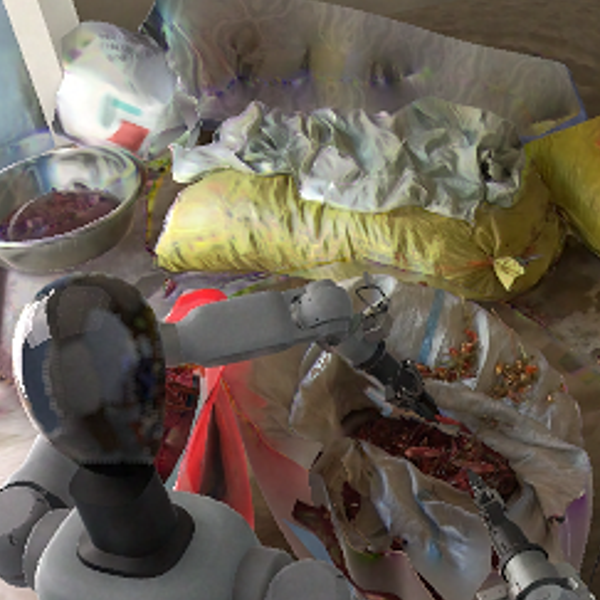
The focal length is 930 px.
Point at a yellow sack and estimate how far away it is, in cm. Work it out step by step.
Pixel: (211, 238)
Edges: (165, 218), (562, 238)
Apparent size = sqrt((562 - 165)**2 + (238 - 218)**2) = 398 px
Physical size ~ 125.4 cm
Distance = focal length * physical size / apparent size = 930 * 125.4 / 398 = 293.0 cm
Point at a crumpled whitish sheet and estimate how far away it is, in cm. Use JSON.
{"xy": [450, 137], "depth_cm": 283.9}
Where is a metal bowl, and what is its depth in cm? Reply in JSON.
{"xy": [92, 238], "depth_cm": 305.8}
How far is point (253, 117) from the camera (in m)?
3.066
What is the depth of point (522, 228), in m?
2.627
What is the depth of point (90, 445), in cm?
94.6
